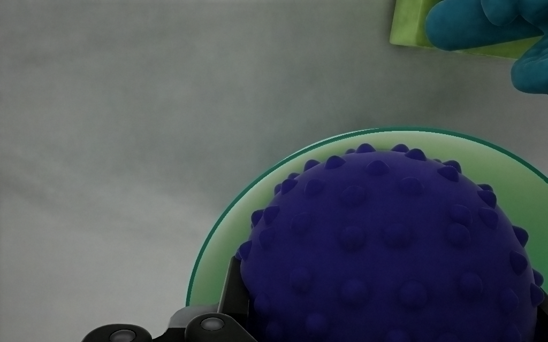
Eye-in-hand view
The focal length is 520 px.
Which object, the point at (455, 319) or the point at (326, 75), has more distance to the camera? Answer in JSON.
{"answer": "point at (326, 75)"}

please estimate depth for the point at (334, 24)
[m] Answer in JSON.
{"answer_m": 0.241}

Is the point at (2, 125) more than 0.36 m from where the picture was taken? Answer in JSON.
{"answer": false}

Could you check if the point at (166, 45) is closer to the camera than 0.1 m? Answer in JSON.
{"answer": false}

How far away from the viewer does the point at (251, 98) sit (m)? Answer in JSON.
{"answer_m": 0.250}

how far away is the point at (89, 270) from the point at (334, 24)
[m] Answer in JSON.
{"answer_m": 0.179}

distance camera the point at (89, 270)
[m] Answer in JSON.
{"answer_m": 0.277}

